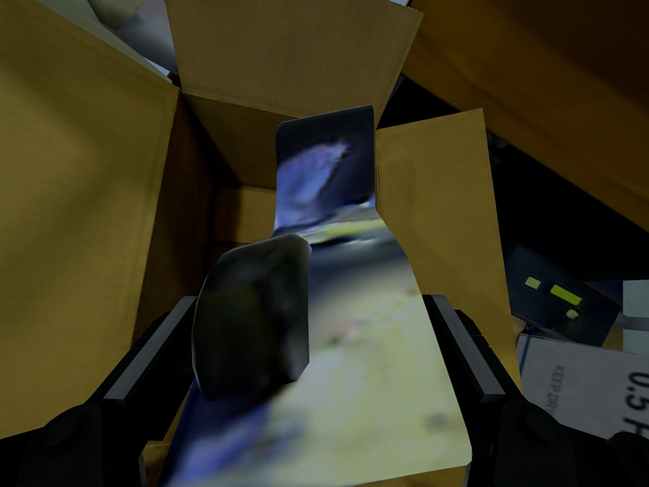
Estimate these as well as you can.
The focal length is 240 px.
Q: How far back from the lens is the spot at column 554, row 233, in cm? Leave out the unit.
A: 47.4
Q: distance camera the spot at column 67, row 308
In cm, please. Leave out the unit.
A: 16.0
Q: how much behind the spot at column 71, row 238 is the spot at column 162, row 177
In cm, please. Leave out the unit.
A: 4.9
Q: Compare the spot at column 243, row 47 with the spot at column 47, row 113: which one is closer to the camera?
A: spot at column 47, row 113
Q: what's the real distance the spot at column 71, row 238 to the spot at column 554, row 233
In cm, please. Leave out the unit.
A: 70.2
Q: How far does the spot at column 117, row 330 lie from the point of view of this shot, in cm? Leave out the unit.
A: 17.8
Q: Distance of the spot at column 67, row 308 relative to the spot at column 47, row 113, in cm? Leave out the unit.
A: 13.4
